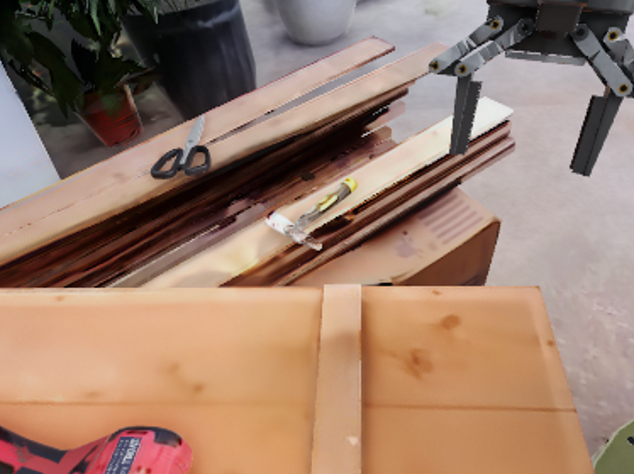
closer one (the dark board @ [226, 187], the lumber board @ [95, 209]): lumber board
deeper of point [529, 347] and point [236, 264]: point [236, 264]
point-to-point distance the dark board @ [226, 187]–the lumber board @ [95, 209] (centimetres): 19.9
range to point [160, 16] (centimetres): 168.2
which farther point [439, 417] vs point [355, 244]: point [355, 244]
camera-to-point [375, 347] distance (centimetres): 41.9
